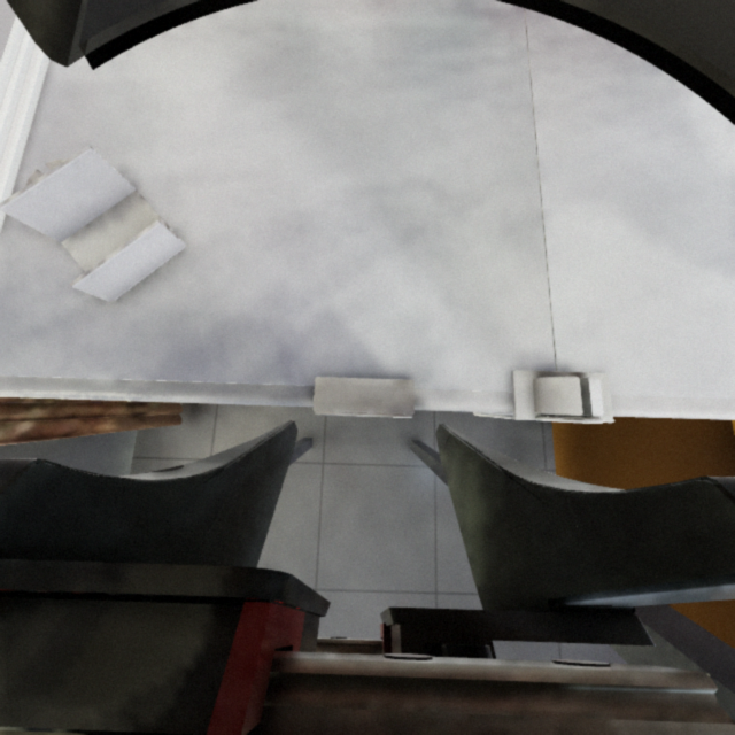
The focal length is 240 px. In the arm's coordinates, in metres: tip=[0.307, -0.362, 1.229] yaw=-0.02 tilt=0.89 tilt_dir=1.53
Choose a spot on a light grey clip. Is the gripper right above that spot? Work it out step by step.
Light grey clip: at (379, 401)
Spot straight below the gripper: (364, 405)
Offset right in the image ≈ 0.008 m
Offset up in the image ≈ 0.011 m
Image right, in the arm's axes = (cos(yaw), sin(yaw)) = (cos(-0.02), sin(-0.02)) = (1.000, -0.020)
Image up, in the arm's axes = (-sin(yaw), cos(yaw)) = (0.020, 1.000)
Move = offset right · image right + offset up · image up = 0.008 · (1.000, -0.020) + 0.011 · (0.020, 1.000) = (0.008, 0.011) m
Target = tip + move = (0.307, -0.362) + (0.008, 0.011) = (0.315, -0.351) m
Distance to move = √(0.008² + 0.011²) = 0.014 m
Lined up (within 0.02 m)? 0.014 < 0.02, so yes
